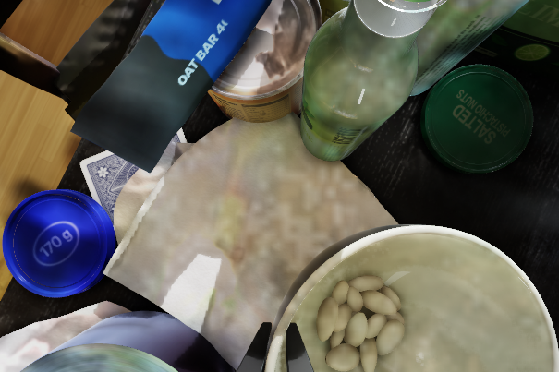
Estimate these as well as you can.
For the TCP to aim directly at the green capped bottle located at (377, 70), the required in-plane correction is 36 millimetres right and 101 millimetres up.
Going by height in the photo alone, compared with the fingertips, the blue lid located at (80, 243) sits higher.
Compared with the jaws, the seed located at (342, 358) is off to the right.
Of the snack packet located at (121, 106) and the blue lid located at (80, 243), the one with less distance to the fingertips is the snack packet.
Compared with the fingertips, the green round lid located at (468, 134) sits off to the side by 146 millimetres right.
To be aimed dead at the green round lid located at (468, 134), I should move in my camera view up.
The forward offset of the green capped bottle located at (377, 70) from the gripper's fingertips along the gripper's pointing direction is 27 millimetres.
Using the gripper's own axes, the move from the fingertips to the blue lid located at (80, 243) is 160 millimetres left, 18 millimetres down and 83 millimetres forward.
